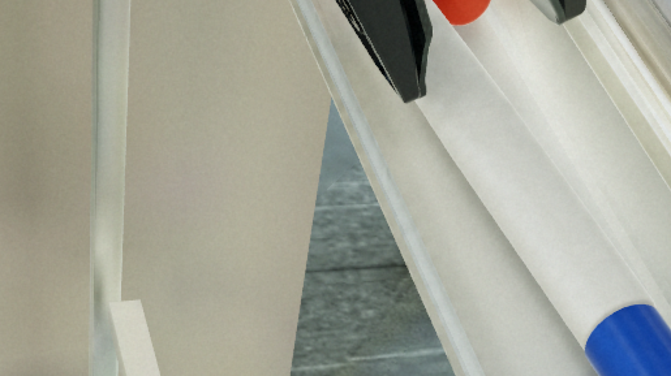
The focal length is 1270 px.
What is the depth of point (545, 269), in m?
0.164
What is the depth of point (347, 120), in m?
0.181
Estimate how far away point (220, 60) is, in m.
0.782
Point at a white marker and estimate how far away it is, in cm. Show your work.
Position in the image: (484, 147)
Endpoints: (474, 189), (540, 144)
Size in pixels = √((540 − 474)² + (189 − 144)²) = 80 px
Real size ≈ 1.1 cm
Distance from the camera = focal length × real size / size in pixels = 1270 × 1.1 / 80 = 17.5 cm
